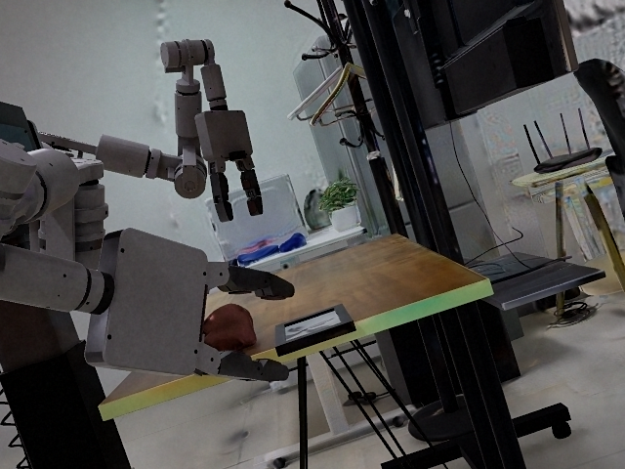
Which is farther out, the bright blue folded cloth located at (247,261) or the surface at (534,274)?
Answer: The bright blue folded cloth located at (247,261)
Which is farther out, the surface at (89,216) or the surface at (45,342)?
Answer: The surface at (45,342)
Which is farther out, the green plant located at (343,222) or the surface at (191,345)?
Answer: The green plant located at (343,222)
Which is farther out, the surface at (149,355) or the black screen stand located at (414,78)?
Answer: The black screen stand located at (414,78)
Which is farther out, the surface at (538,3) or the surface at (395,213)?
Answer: The surface at (395,213)
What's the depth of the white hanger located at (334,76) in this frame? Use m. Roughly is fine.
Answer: 2.3 m
